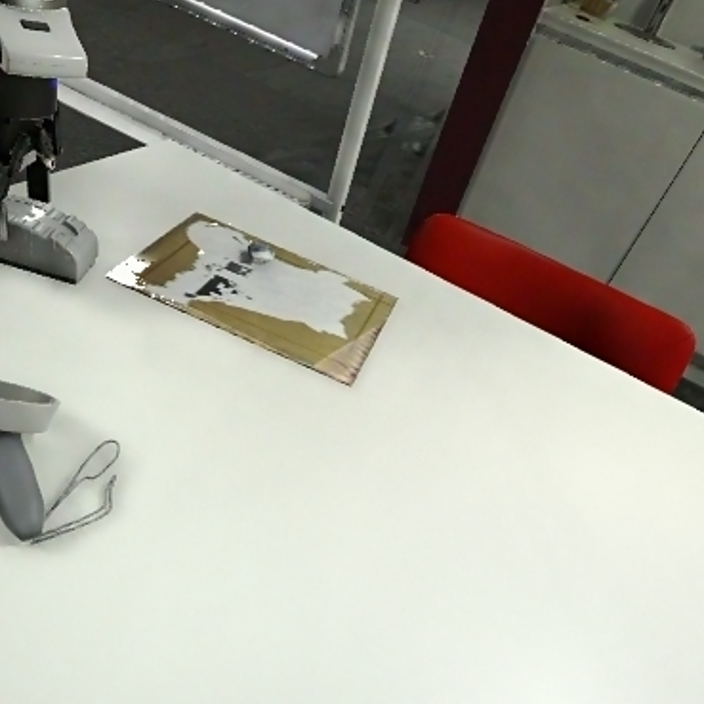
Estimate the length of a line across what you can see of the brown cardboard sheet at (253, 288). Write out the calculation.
Physical span ≈ 29.4 cm
Endpoints: (150, 242), (375, 342)
Span in the image = sqrt((375 - 150)^2 + (342 - 242)^2) = 246 px
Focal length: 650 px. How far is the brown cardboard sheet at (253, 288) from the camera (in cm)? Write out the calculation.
Distance = focal length * physical span / span in the image = 650 * 29.4 / 246 = 77.7 cm
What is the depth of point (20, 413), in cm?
47.3
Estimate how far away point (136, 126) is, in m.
1.172
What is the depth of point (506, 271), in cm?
105.8
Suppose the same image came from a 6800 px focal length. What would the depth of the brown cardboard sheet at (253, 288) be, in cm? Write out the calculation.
Distance = focal length * physical span / span in the image = 6800 * 29.4 / 246 = 812.7 cm
